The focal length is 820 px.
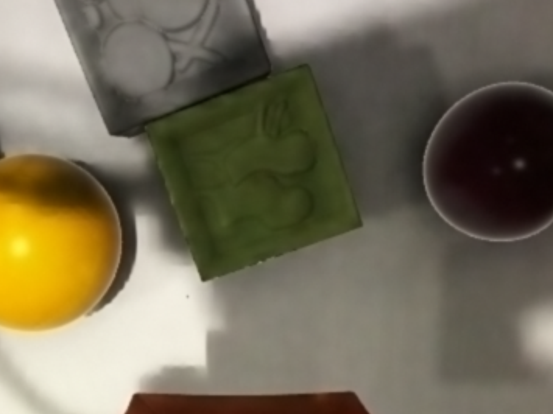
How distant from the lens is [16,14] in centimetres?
30.2

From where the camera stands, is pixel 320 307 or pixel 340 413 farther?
pixel 320 307

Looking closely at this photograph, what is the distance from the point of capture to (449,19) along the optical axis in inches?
12.34

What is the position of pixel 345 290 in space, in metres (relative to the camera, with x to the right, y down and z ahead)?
(0.026, 0.032, 0.319)

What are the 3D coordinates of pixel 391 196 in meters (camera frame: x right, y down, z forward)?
(0.043, -0.003, 0.317)

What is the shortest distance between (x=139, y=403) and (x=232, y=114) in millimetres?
103

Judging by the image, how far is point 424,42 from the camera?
0.31 metres

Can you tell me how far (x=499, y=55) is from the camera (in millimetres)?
316

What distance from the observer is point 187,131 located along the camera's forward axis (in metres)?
0.26

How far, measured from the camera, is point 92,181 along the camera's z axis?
280mm

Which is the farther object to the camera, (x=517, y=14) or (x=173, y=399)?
(x=517, y=14)

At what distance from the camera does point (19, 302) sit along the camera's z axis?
0.26m

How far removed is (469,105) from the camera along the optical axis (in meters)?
0.28

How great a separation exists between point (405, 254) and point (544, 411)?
8.5cm

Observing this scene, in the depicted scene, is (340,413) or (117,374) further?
(117,374)

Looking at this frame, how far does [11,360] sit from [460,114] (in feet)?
0.62

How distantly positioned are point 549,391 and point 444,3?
0.15m
